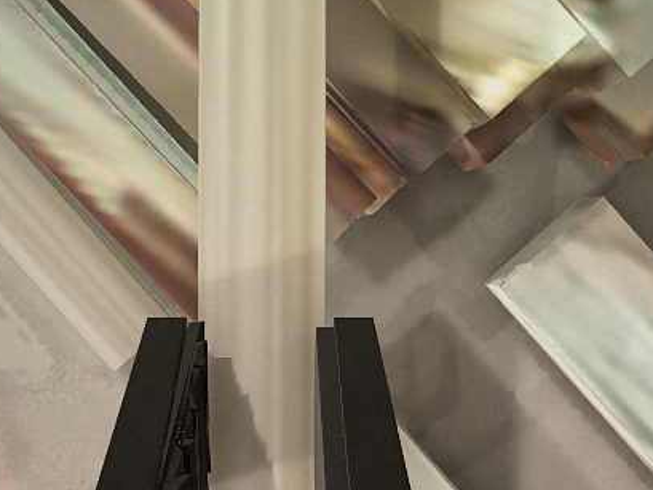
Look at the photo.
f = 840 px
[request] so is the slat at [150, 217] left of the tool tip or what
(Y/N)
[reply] Y.
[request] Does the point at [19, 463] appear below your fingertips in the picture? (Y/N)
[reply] Y.
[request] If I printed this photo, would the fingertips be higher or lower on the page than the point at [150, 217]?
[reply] Lower.
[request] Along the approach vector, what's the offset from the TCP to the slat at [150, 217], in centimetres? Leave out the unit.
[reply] 5.1
